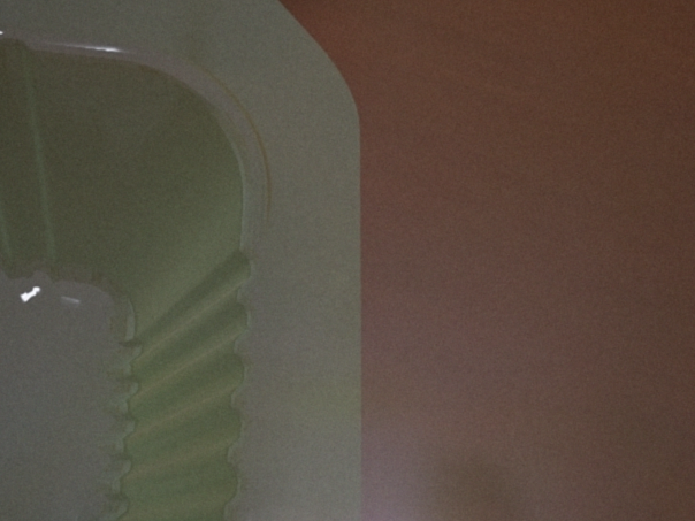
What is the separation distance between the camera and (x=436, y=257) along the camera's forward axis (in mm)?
191

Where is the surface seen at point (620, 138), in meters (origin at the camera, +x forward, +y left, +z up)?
(0.206, -0.054, 0.024)

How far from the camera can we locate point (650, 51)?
21.4 cm

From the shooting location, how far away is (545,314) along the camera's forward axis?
0.624ft

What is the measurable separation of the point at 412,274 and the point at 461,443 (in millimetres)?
32

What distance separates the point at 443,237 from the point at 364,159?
0.069 ft

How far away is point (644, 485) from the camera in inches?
7.17

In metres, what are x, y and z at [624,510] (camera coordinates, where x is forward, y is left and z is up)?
(0.180, -0.048, -0.043)

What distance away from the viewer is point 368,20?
20.6 cm

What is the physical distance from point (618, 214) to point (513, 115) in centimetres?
2.8

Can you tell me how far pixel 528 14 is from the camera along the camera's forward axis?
0.21 meters

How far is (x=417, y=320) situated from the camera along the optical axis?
0.610ft

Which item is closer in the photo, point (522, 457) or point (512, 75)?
point (522, 457)

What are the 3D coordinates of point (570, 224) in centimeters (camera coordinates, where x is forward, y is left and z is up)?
(19.8, -4.2, 0.7)

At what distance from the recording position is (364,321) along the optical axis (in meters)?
0.18

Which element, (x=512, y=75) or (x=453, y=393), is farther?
(x=512, y=75)

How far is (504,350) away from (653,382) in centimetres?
2.8

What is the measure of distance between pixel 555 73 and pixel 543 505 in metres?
0.09

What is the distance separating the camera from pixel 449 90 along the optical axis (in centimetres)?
20.3

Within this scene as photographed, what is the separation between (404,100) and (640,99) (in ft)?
0.16

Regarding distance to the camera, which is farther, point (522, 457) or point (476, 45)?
point (476, 45)
